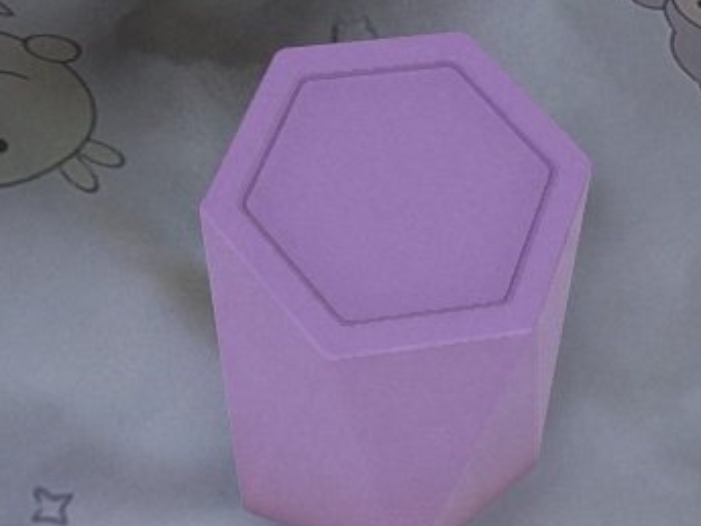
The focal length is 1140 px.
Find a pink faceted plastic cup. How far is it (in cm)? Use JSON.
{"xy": [341, 339], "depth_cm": 14.5}
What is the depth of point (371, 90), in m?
0.160
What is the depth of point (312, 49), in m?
0.160
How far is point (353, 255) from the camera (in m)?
0.151
